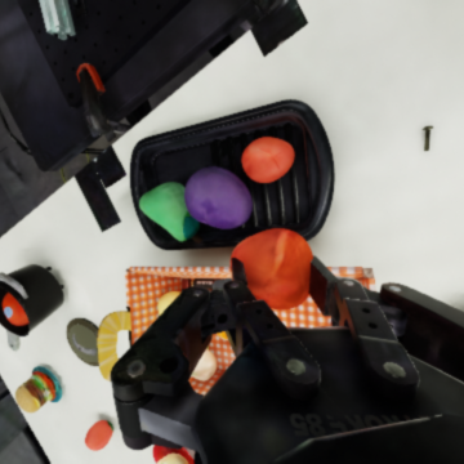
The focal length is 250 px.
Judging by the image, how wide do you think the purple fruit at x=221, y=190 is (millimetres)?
I'd put it at 81 millimetres.
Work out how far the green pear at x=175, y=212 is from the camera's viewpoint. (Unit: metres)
Estimated at 0.303 metres.
